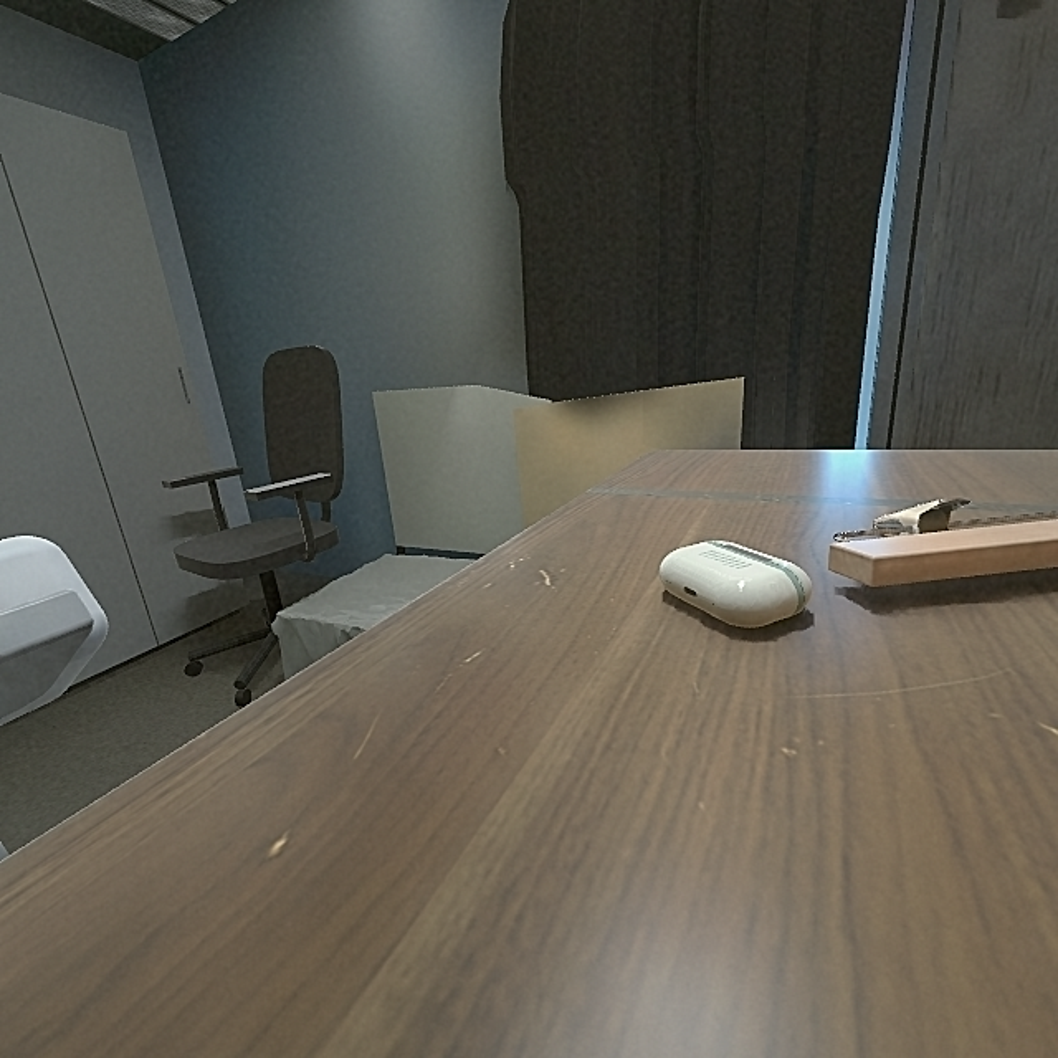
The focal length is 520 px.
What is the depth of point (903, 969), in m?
0.09
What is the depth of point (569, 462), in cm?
184.9
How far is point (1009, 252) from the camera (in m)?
1.28
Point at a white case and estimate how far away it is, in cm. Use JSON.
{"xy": [693, 579], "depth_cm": 22.3}
